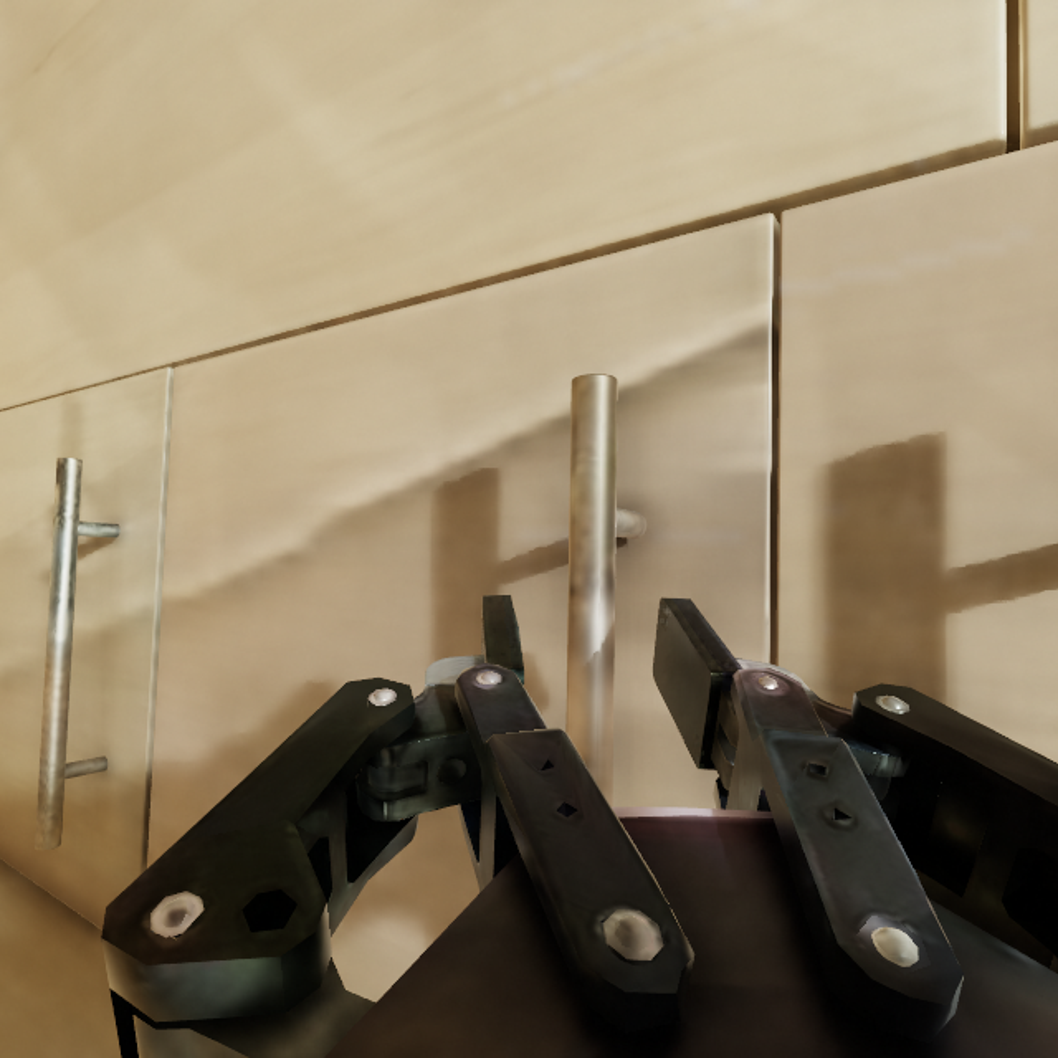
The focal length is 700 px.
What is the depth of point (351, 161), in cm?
29.2
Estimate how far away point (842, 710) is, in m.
0.124
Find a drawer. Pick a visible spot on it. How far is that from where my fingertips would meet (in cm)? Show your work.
Where the fingertips would meet: pixel (581, 633), depth ≈ 17.0 cm
Drawer: pixel (93, 612), depth ≈ 40.1 cm
Ahead = object depth - fingertip depth = 40.1 - 17.0 = 23.1 cm
Right of the fingertips ≈ -23.8 cm
Down from the fingertips ≈ 2.3 cm
Total distance = sqrt(ahead^2 + right^2 + down^2) = sqrt(23.1^2 + (-23.8)^2 + 2.3^2) = 33.2 cm
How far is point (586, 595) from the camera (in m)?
0.175
